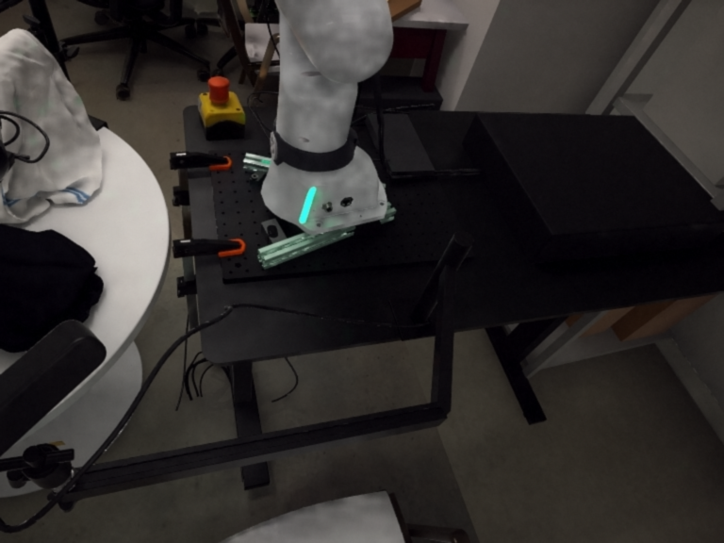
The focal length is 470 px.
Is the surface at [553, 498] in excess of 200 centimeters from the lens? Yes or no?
no
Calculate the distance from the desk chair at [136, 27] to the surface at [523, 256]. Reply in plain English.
In the real scene, the desk chair at [136, 27] and the surface at [523, 256] are separated by 225.2 centimeters, point to point.
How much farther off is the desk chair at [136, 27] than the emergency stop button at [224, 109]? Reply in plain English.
The desk chair at [136, 27] sits deeper in the scene than the emergency stop button at [224, 109], by 135.1 centimeters.
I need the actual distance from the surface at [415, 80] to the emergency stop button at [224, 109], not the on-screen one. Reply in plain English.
The straight-line distance between the surface at [415, 80] and the emergency stop button at [224, 109] is 134.5 centimeters.
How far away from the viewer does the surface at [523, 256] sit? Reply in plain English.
The depth of the surface at [523, 256] is 92.2 centimeters.
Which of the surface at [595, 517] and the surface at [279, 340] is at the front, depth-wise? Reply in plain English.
Of the surface at [595, 517] and the surface at [279, 340], the shallower in depth is the surface at [279, 340].
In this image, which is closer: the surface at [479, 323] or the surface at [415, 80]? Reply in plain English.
Between the surface at [479, 323] and the surface at [415, 80], the one more in the foreground is the surface at [479, 323].
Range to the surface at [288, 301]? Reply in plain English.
The surface at [288, 301] lies at roughly 74.9 centimeters from the camera.
